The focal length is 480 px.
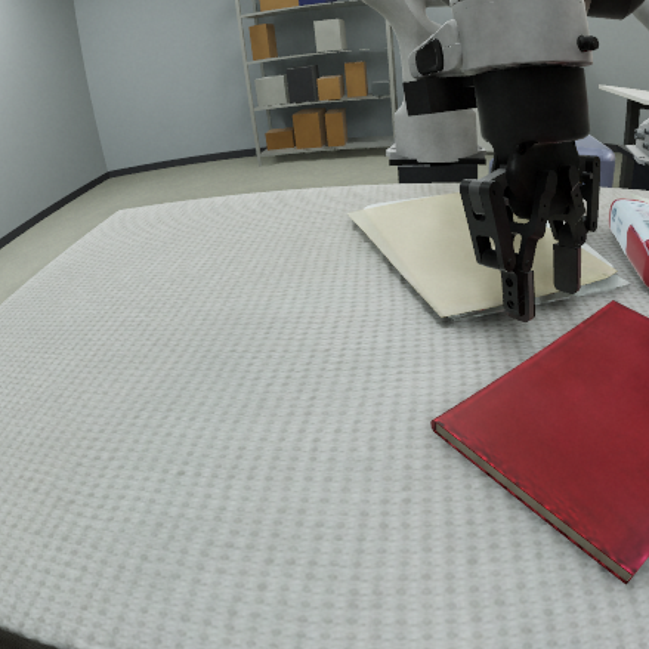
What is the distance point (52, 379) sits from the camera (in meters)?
0.372

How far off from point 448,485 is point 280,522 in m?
0.092

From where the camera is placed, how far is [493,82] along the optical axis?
25.0 cm

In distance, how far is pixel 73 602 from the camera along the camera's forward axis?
197mm

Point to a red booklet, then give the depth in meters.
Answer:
(599, 479), 0.211 meters

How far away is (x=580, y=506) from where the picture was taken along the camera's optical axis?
0.657ft

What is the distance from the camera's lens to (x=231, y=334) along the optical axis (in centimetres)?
39.5

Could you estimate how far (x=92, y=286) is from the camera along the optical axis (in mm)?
525

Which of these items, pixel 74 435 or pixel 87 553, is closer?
pixel 87 553

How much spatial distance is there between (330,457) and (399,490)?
0.154ft

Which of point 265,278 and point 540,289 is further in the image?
point 265,278

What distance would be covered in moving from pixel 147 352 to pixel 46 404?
0.322ft

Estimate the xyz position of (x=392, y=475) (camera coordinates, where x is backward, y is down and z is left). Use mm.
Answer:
(-253, 83, -37)

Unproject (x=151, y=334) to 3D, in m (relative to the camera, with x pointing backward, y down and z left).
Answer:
(-0.412, 0.009, 0.156)

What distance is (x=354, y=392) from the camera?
0.316m

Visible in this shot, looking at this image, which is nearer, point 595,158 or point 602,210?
point 595,158

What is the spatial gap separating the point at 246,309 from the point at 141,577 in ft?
0.853

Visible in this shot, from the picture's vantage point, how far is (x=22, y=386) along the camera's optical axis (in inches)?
14.49
